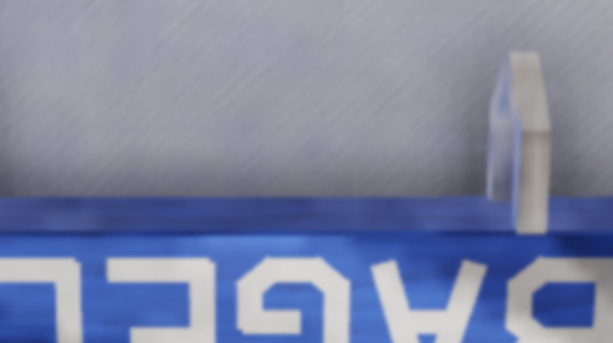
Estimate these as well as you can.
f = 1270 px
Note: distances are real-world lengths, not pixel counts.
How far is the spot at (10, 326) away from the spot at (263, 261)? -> My estimate is 2.4 cm.
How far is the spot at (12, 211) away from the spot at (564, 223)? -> My estimate is 5.1 cm.
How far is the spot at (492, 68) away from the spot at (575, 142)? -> My estimate is 1.2 cm.
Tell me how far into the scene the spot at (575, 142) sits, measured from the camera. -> Roughly 14.2 cm.
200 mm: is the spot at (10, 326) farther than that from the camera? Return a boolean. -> False
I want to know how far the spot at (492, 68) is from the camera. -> 13.9 cm, roughly.
